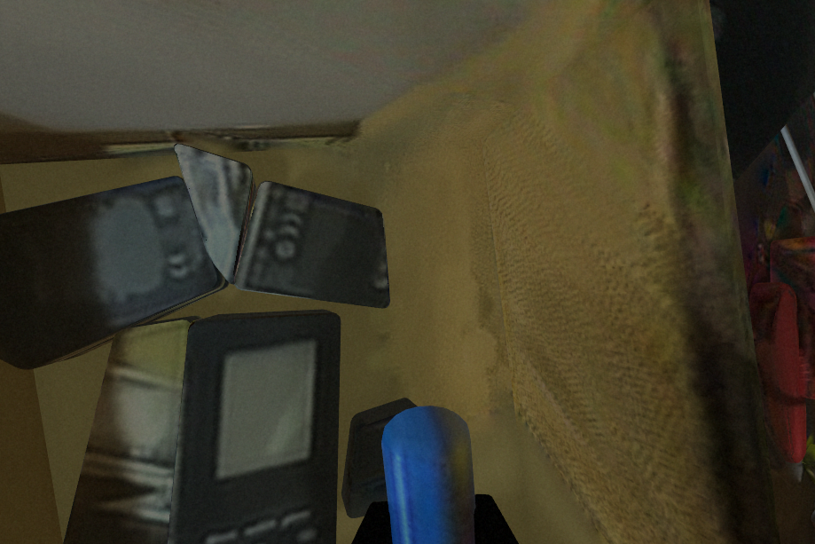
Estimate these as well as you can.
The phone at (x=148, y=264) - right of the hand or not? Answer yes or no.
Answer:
No
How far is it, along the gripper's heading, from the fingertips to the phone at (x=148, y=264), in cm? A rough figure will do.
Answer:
Roughly 5 centimeters
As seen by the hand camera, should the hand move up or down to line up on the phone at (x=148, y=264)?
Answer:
Up
